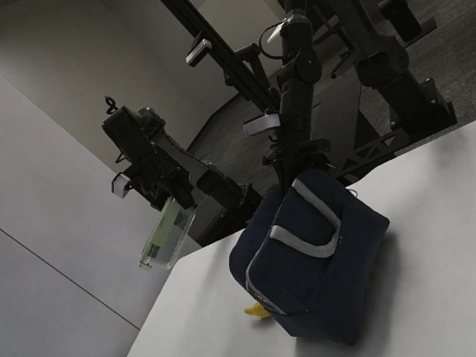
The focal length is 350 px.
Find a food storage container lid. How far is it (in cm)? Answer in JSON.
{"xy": [172, 210], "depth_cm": 62.9}
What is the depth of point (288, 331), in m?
0.58
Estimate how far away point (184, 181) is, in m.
0.65
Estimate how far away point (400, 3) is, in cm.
121.2
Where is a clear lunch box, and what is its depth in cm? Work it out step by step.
Position in the image: (158, 260)
Endpoints: (156, 267), (184, 209)
Span in the image = √((184 - 156)² + (267 - 209)²) = 64 px
True span ≈ 11.7 cm
Distance from the camera = focal length · true span / span in the image = 350 · 11.7 / 64 = 64.0 cm
